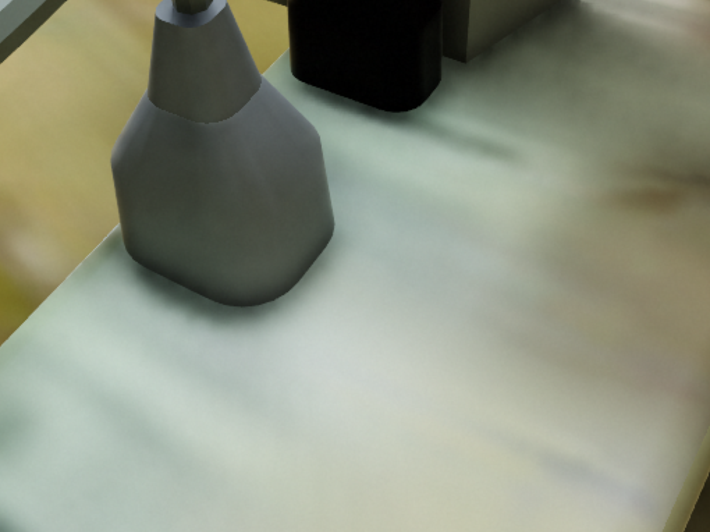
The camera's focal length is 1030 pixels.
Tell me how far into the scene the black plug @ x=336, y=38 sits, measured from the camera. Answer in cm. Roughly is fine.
14 centimeters
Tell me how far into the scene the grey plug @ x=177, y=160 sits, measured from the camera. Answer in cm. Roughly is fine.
11 centimeters
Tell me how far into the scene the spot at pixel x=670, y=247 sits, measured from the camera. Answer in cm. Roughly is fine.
13 centimeters
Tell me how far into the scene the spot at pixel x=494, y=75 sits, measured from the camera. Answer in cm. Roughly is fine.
15 centimeters
